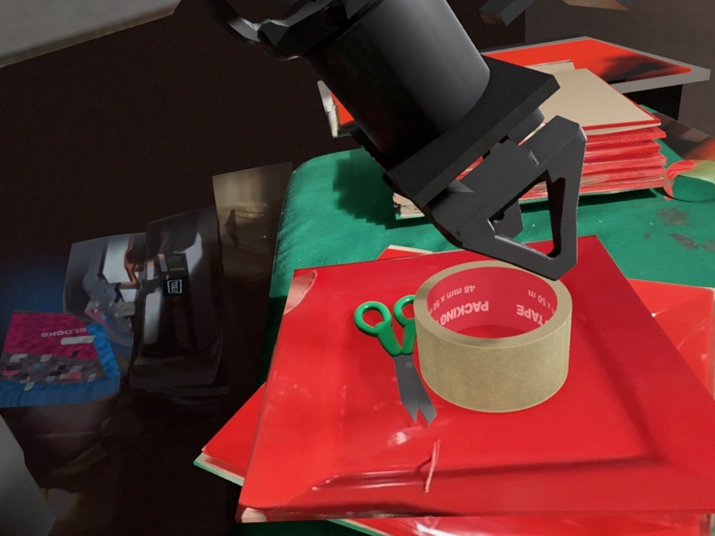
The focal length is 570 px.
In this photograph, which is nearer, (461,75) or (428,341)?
(461,75)

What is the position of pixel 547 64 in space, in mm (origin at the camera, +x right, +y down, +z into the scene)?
(245, -263, 733)

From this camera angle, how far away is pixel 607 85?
0.647 metres

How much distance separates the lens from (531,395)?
0.318 meters

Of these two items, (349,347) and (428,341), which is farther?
(349,347)

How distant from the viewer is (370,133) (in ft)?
0.779

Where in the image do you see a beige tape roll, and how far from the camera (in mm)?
[447,303], 376 mm

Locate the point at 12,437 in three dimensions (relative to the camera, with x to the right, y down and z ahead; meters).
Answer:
(-0.469, 0.231, 0.773)

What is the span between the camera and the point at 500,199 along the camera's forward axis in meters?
0.223

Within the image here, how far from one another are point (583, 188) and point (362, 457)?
1.232ft

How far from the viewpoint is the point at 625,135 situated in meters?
0.535

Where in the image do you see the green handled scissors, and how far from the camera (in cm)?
(412, 391), 34.0 cm

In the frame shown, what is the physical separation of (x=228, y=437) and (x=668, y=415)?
244 mm

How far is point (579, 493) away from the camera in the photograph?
0.858 feet

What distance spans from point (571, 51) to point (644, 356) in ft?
2.571

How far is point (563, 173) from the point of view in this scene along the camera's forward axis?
0.752 ft

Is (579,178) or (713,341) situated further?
(713,341)

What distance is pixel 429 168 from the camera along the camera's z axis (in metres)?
0.214

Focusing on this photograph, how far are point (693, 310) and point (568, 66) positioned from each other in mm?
456

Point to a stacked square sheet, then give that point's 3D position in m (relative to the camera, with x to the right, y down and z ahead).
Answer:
(632, 123), at (0.256, -0.135, 0.530)
